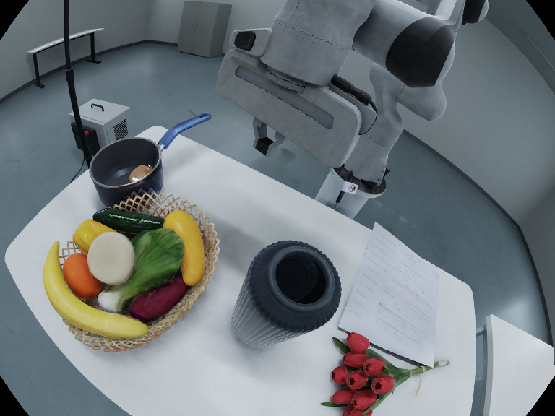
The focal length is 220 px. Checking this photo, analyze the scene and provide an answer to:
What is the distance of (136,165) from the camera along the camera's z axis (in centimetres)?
47.0

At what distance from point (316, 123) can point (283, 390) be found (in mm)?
385

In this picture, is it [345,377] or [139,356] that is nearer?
[139,356]

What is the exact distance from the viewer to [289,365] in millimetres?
304

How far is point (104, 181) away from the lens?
1.333 ft

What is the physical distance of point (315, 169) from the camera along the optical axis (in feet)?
6.485

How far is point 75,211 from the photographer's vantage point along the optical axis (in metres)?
0.351

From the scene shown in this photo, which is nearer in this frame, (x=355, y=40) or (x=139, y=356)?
(x=355, y=40)

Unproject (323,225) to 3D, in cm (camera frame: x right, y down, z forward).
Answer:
(11.0, 4.2, 52.5)

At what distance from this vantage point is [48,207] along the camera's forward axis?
326 mm

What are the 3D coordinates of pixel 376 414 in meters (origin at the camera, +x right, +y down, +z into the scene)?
(0.183, 0.383, 0.257)

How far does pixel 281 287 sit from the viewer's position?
1.051 feet

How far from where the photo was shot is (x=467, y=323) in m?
0.429

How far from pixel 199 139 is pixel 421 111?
1.761m

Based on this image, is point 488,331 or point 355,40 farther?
point 488,331

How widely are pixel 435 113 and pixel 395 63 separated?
41.4 centimetres

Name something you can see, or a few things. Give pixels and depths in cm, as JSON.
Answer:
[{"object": "green leafy vegetable", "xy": [157, 253], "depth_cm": 28.8}, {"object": "yellow elongated produce", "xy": [190, 230], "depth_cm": 34.9}, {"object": "yellow banana", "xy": [63, 295], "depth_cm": 18.9}, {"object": "dark grey ribbed vase", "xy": [261, 313], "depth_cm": 17.4}, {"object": "flowers", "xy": [370, 379], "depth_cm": 30.3}, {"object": "white paper sheet", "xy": [407, 321], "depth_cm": 40.0}]

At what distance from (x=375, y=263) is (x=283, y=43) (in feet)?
1.598
